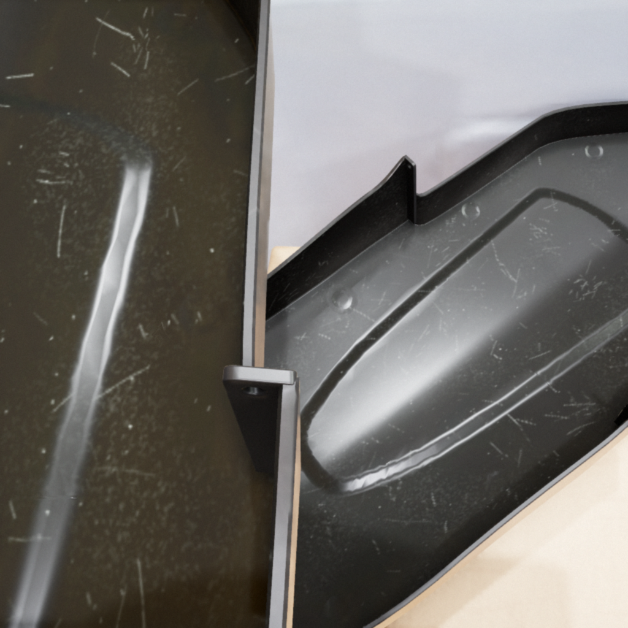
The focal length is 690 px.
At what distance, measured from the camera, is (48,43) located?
160 mm

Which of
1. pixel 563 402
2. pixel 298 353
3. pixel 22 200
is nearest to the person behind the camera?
pixel 22 200

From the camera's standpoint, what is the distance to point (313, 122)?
0.388m

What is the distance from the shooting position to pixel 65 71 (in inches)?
6.17

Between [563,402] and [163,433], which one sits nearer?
[163,433]

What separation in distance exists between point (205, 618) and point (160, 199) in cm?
7.9

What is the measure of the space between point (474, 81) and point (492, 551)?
228mm

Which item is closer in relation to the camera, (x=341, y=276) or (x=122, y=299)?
(x=122, y=299)

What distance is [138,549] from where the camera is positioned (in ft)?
0.361

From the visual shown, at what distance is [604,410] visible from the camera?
0.289 m

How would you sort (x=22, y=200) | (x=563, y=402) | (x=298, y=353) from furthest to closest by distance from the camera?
(x=298, y=353) > (x=563, y=402) > (x=22, y=200)

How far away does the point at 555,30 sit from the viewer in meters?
0.322

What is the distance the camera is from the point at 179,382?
121mm

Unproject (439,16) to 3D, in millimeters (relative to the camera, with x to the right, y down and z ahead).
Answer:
(58, -138, 320)

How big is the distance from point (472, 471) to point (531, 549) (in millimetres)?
37

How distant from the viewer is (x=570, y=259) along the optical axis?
0.334 metres

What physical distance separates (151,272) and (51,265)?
0.066 feet

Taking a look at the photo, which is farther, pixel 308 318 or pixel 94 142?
pixel 308 318

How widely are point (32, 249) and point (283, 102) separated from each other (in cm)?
26.4

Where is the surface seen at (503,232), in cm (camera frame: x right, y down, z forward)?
(9.4, -4.1, 34.1)

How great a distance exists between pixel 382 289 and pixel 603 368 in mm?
105

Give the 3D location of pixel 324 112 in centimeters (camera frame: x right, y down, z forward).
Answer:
(0.6, -11.1, 38.1)

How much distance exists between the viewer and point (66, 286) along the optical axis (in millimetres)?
132
